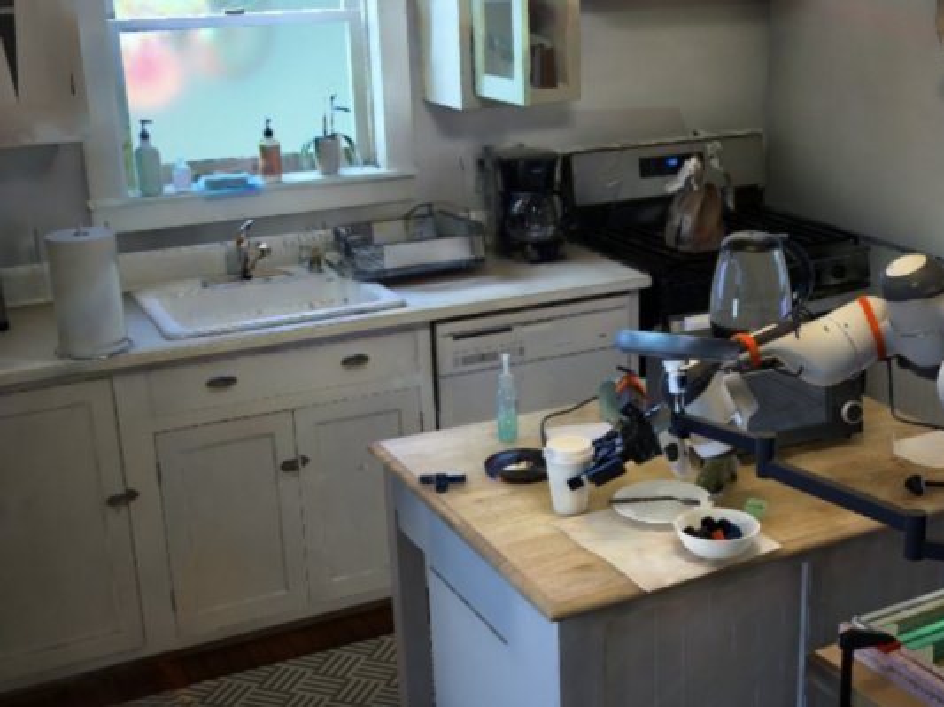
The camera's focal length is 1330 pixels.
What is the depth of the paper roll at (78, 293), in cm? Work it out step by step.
Real size ~ 15.8 cm
Edges: (53, 298), (121, 286)
Size in pixels = sqrt((121 - 53)**2 + (298 - 286)**2) = 69 px
Distance = focal length * real size / size in pixels = 1330 * 15.8 / 69 = 304.6 cm
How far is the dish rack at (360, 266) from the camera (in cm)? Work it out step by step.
Real size ~ 44.2 cm
Edges: (326, 257), (468, 242)
Size in pixels = sqrt((468 - 326)**2 + (257 - 242)**2) = 143 px
Distance = focal length * real size / size in pixels = 1330 * 44.2 / 143 = 411.1 cm
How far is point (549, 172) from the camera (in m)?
4.005
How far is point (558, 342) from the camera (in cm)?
379.6
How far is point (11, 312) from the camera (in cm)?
358.9
